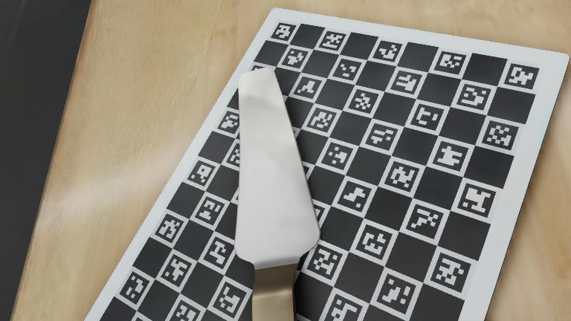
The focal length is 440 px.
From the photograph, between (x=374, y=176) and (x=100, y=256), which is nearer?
(x=374, y=176)

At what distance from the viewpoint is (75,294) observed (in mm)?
279

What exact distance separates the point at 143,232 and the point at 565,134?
0.817 feet

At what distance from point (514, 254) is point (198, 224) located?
0.571ft

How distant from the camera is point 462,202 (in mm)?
225

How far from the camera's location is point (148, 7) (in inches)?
15.42

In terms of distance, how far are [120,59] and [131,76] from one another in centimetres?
2.6

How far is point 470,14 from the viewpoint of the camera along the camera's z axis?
283 mm

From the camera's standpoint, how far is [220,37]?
13.59 inches

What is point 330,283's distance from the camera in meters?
0.227

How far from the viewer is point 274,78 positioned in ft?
0.894

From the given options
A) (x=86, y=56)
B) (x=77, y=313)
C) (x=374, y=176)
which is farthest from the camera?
(x=86, y=56)

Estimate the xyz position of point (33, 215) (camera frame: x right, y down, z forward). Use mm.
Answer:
(-294, 64, 508)

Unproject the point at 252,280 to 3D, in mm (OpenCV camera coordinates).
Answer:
(-18, 66, 240)

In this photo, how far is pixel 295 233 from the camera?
0.242 meters

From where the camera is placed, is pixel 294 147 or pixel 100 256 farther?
pixel 100 256

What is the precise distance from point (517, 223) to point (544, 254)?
19mm
